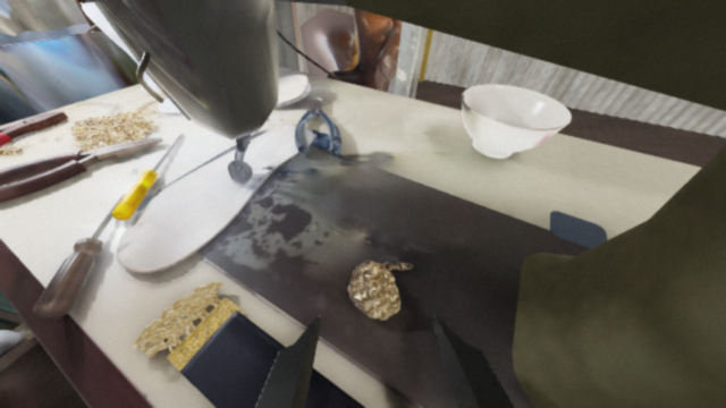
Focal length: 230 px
Input: Of the two, the dark belt at pixel (231, 376) and the white container at pixel (531, 118), which one is farther back?
Output: For the dark belt at pixel (231, 376) versus the white container at pixel (531, 118), the deeper object is the white container.
Input: Depth estimate for the needle nose pliers at pixel (57, 163), please.
Output: The z-distance from the camera to the needle nose pliers at pixel (57, 163) is 25.7 centimetres.
Input: Find the distance between the white insole at pixel (185, 220) and the camera.
Output: Measured from the camera, the white insole at pixel (185, 220) is 21.3 centimetres away.
